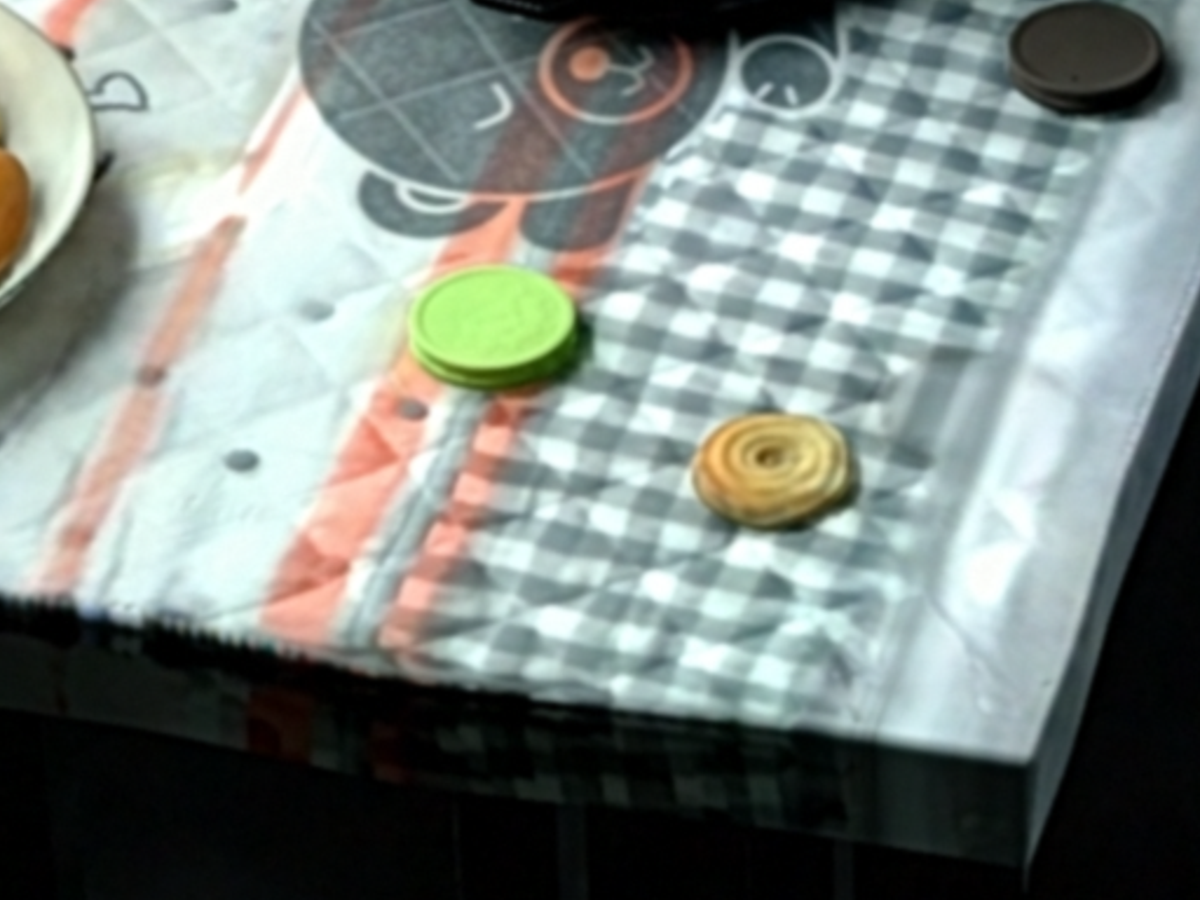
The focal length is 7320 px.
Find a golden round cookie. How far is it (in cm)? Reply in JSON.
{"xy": [767, 474], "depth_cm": 185.1}
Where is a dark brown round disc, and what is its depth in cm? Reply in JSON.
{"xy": [1114, 41], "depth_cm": 199.6}
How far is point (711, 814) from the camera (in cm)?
181.5
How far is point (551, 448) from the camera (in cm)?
186.8
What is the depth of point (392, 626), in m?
1.812
